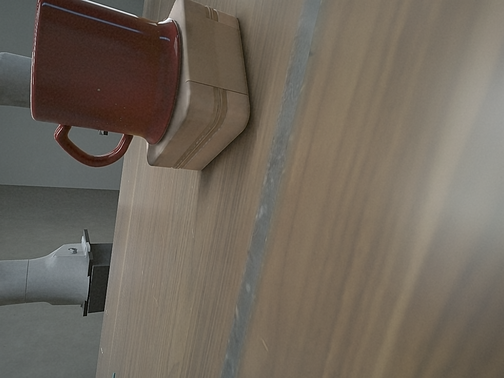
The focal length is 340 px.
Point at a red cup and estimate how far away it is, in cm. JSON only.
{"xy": [102, 78], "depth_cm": 20.1}
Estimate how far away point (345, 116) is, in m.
0.16
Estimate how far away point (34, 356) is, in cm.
124.4
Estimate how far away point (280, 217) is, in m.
0.19
